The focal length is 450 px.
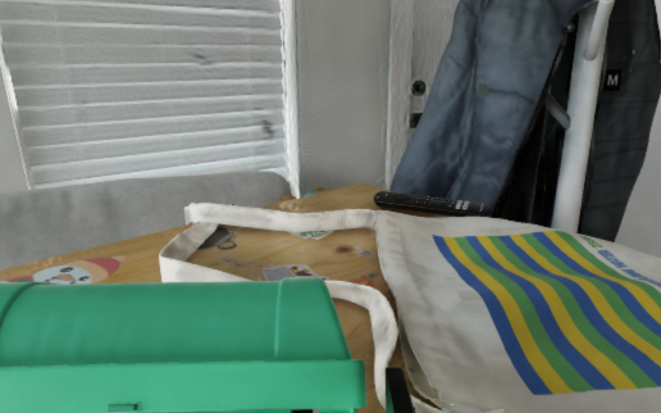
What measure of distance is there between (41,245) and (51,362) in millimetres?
1239

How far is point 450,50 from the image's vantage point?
2.601 ft

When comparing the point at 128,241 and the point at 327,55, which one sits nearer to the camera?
the point at 128,241

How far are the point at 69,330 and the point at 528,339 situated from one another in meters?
0.296

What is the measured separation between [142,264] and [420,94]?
167.9cm

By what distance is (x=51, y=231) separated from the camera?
1196mm

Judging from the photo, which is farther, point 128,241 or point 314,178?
point 314,178

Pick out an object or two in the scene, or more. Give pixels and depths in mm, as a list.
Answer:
- coat stand (574, 134): 680 mm
- printed tote bag (624, 367): 294 mm
- black remote (415, 200): 612 mm

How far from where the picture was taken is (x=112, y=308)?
144mm

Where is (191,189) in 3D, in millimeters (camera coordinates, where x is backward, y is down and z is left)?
(-1390, -52, 418)

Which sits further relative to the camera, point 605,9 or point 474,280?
point 605,9

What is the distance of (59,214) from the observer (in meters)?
1.208

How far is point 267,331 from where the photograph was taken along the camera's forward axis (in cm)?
14.0

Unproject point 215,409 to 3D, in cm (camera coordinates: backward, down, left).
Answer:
(-12.8, 5.7, 3.2)

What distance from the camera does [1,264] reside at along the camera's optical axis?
115.1cm

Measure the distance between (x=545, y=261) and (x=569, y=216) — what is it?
0.307 metres

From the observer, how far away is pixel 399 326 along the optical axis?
1.131 feet

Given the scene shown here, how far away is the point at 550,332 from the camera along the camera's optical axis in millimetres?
335
